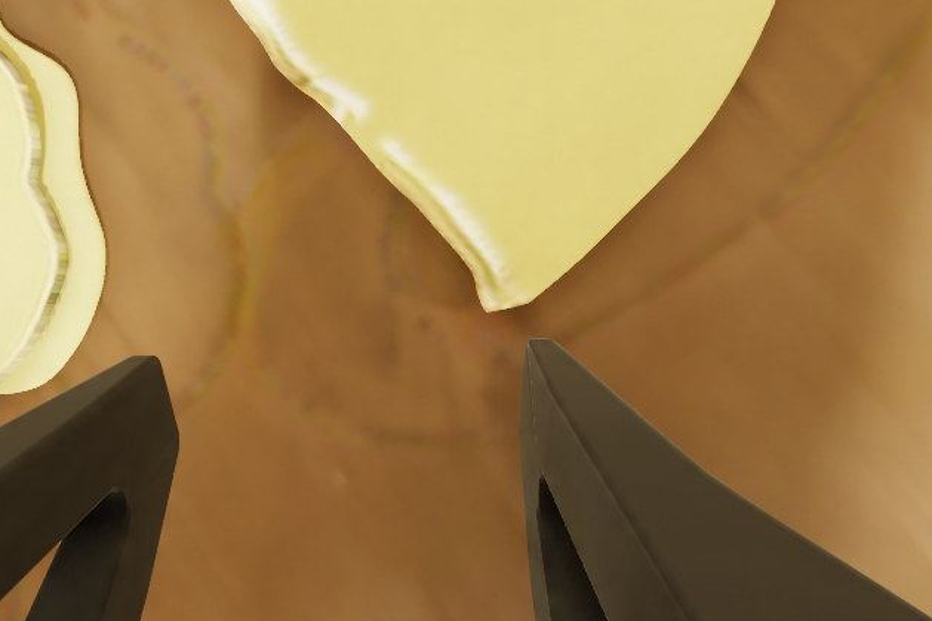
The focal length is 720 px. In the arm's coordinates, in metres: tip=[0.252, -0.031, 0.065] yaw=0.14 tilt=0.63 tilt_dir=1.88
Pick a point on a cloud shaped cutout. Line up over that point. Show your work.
Cloud shaped cutout: at (85, 255)
Spot straight below the gripper: (413, 358)
Error right in the image ≈ -0.066 m
Error up in the image ≈ 0.020 m
Image right, in the arm's axes = (cos(yaw), sin(yaw)) = (cos(0.14), sin(0.14)) = (0.990, 0.140)
Image up, in the arm's axes = (-sin(yaw), cos(yaw)) = (-0.140, 0.990)
Move = error right × image right + error up × image up = -0.066 × (0.990, 0.140) + 0.020 × (-0.140, 0.990) = (-0.068, 0.011) m
New position = tip + move = (0.252, -0.031) + (-0.068, 0.011) = (0.184, -0.020) m
Distance to move = √((-0.068)² + 0.011²) = 0.069 m
Lined up before the move (within 0.02 m)? 0.069 ≥ 0.02, so no
